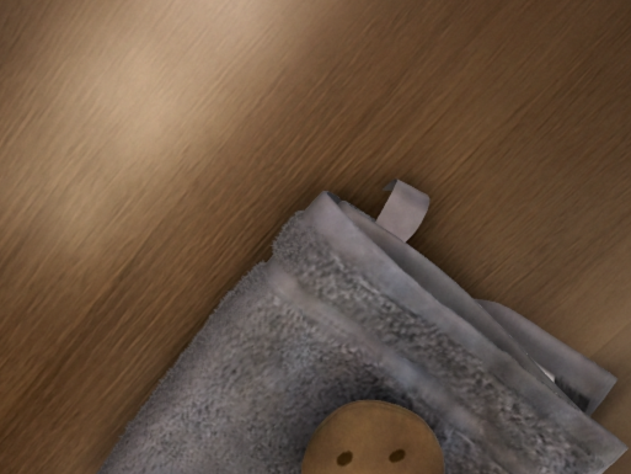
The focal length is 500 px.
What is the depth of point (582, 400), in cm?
21.6
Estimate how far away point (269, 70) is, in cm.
18.9
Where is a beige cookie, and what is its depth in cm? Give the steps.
Position in the image: (385, 443)
Endpoints: (301, 469), (444, 469)
Apparent size = 444 - 301 = 143 px
Physical size ≈ 5.2 cm
Distance from the camera = focal length · physical size / apparent size = 500 · 5.2 / 143 = 18.2 cm
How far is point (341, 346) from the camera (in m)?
0.198
